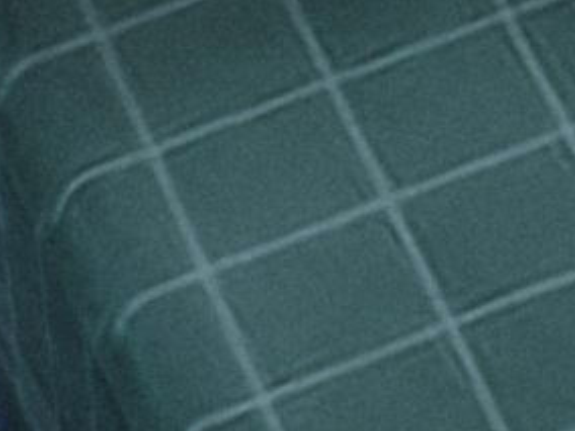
The estimated depth of pixel 278,255 from the camera is 33.8 inches.
The depth of pixel 569,363 is 32.8 inches.
The distance between the lens and pixel 349,112 is 34.6 inches.
In camera coordinates, pixel 480,75 has a depth of 34.7 inches.
Pixel 57,102 sits 35.1 inches from the camera.
From the look of it, pixel 122,308 is 33.9 inches from the camera.
The distance separating pixel 569,363 and pixel 349,112 is roughly 3.6 inches.
